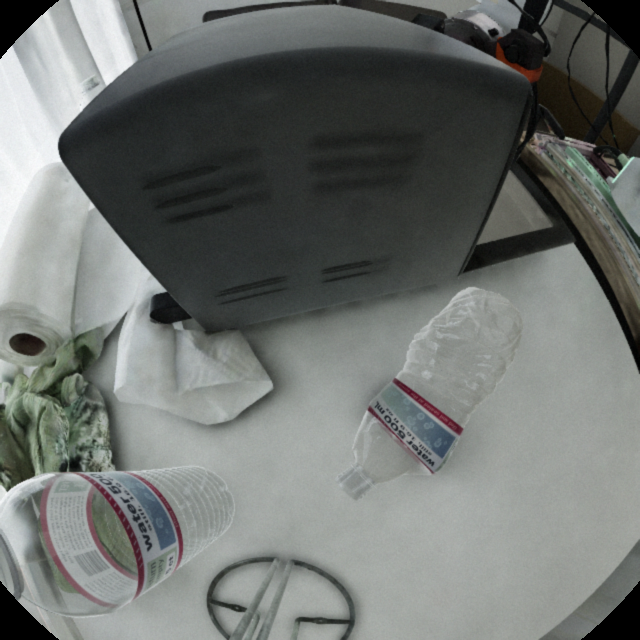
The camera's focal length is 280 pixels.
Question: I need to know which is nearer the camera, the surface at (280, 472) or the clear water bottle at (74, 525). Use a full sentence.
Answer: Comparing the surface at (280, 472) with the clear water bottle at (74, 525), the nearer to the camera is the clear water bottle at (74, 525).

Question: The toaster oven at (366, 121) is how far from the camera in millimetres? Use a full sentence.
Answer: The distance between the lens and the toaster oven at (366, 121) is 90 millimetres.

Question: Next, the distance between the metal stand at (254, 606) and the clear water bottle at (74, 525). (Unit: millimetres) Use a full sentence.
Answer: The real-world distance between the metal stand at (254, 606) and the clear water bottle at (74, 525) is approximately 104 millimetres.

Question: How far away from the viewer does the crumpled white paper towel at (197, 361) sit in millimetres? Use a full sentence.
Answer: The crumpled white paper towel at (197, 361) appears at a camera distance of 192 millimetres.

